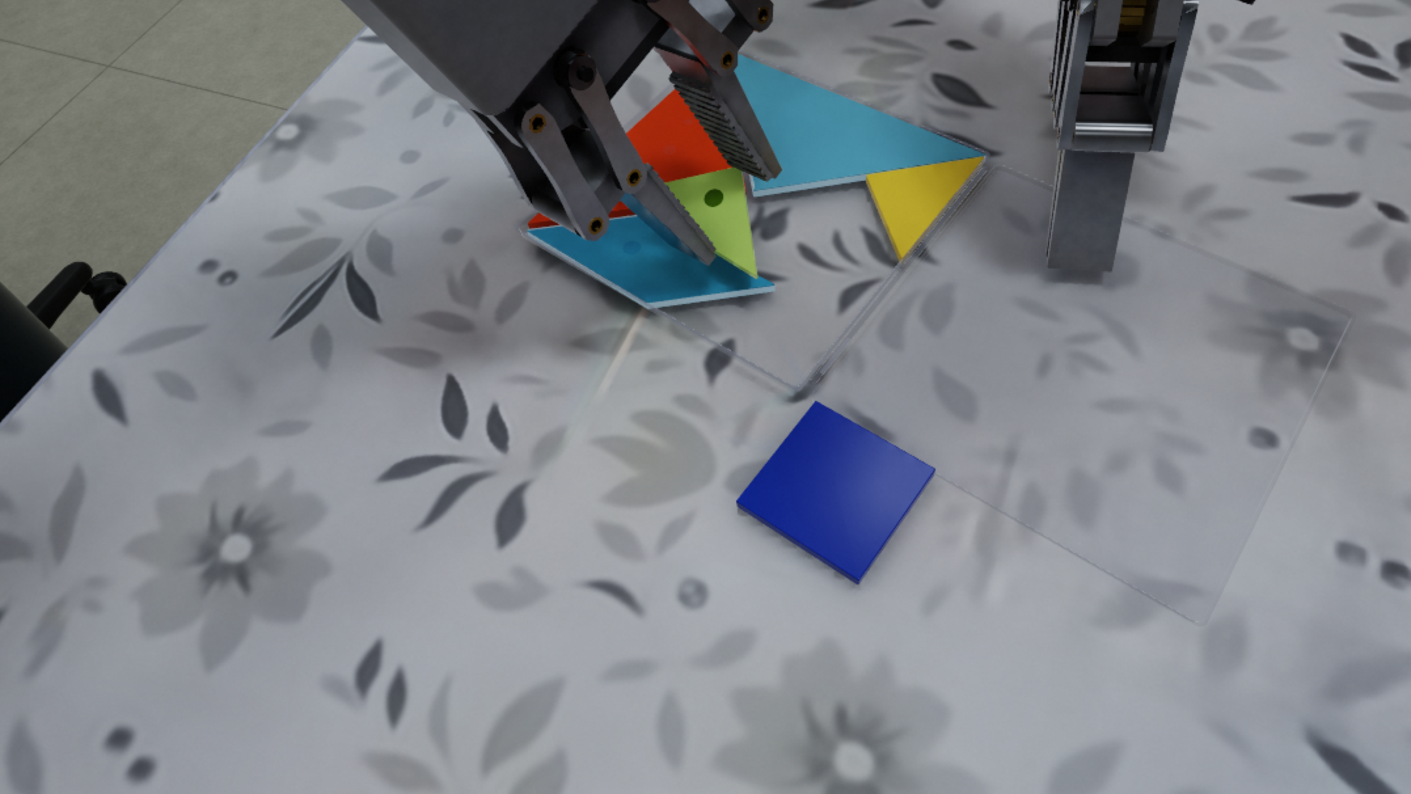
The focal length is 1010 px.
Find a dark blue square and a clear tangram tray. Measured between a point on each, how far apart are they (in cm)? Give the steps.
Dark blue square: at (843, 488), depth ~ 34.2 cm
Clear tangram tray: at (1019, 415), depth ~ 35.6 cm
Offset across the image ~ 6.9 cm
Depth offset = 35.6 - 34.2 = 1.4 cm
Straight-line distance = sqrt(offset across the image**2 + depth offset**2) = sqrt(6.9**2 + 1.4**2) = 7.0 cm
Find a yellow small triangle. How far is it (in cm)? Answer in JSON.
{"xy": [920, 195], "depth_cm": 41.6}
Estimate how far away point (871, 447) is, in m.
0.350
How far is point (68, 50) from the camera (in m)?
1.819
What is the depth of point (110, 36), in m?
1.835
